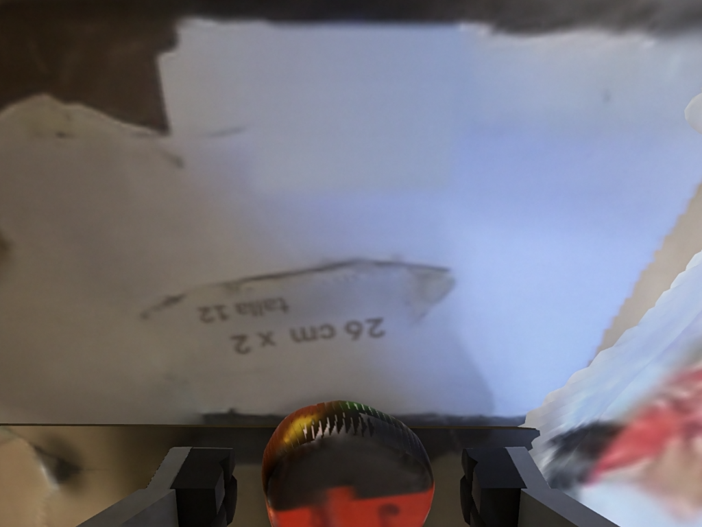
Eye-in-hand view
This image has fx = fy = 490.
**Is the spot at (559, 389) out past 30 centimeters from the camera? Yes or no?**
No

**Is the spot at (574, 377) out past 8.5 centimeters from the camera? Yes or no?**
Yes

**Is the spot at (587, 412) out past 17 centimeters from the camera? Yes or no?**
No

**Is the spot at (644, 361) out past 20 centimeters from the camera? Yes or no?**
No

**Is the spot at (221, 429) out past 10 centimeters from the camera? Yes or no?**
Yes

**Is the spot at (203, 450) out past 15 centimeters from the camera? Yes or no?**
No

